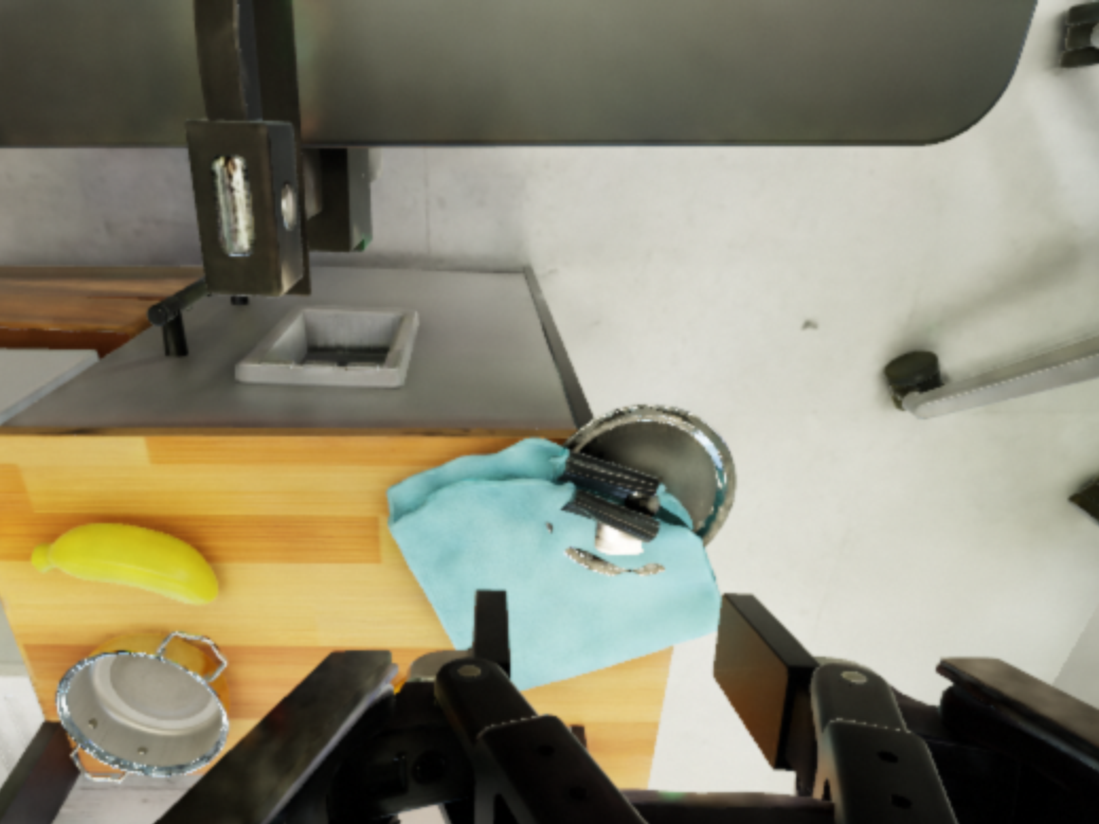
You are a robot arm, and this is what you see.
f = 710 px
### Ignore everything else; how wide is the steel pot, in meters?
Approximately 0.098 meters.

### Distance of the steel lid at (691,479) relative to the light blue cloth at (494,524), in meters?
My estimate is 0.103 meters.

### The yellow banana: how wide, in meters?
0.031 meters or so.

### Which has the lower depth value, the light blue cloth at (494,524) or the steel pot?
It's the light blue cloth.

